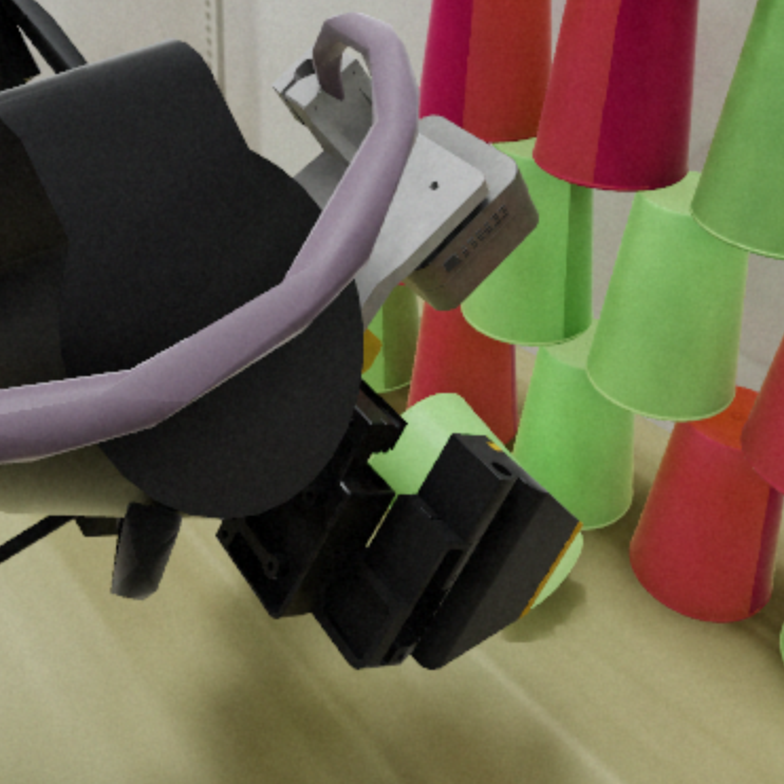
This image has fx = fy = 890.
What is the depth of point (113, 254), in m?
0.119
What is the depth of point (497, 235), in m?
0.240
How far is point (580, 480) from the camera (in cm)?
39.5
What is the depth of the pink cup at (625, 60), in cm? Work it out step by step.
Actual size: about 5.0 cm
Edges: (554, 55), (695, 65)
Apparent size = sqrt((695 - 554)^2 + (65 - 55)^2) = 141 px
Depth = focal length * actual size / apparent size = 890 * 5.0 / 141 = 31.6 cm
